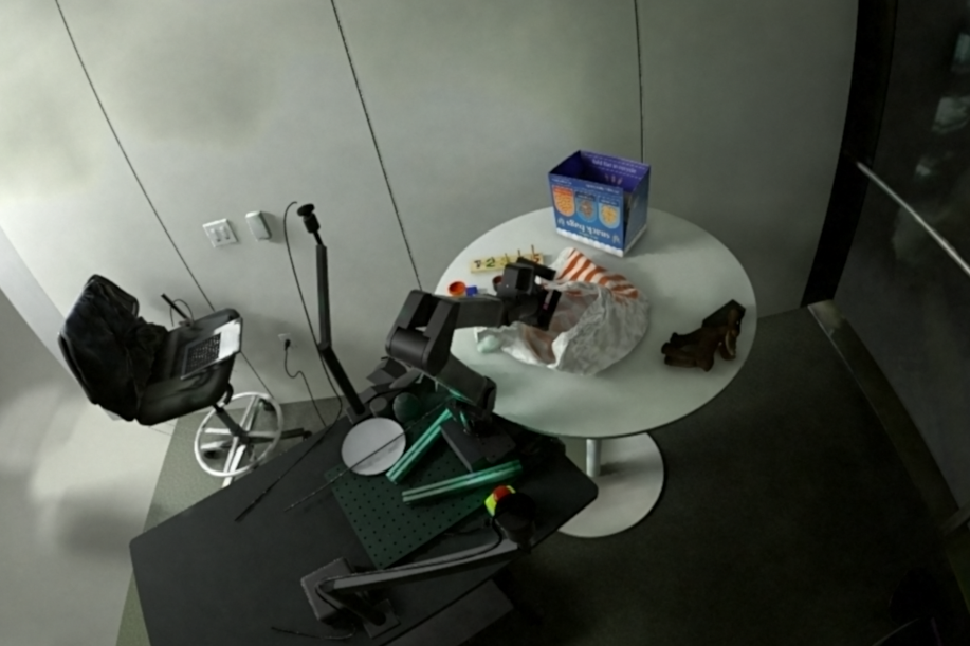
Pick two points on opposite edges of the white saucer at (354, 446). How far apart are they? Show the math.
True size ≈ 15.3 cm
Opposite edges: (341, 454), (392, 420)
Size in pixels = sqrt((392 - 341)^2 + (454 - 420)^2) = 61 px
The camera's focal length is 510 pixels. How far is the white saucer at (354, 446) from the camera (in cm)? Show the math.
Depth = focal length * true size / size in pixels = 510 * 15.3 / 61 = 127.9 cm
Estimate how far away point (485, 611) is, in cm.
148.3
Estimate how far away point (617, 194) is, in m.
1.334
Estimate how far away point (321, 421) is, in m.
2.575
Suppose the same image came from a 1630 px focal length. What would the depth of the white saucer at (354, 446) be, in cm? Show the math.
Depth = focal length * true size / size in pixels = 1630 * 15.3 / 61 = 408.8 cm
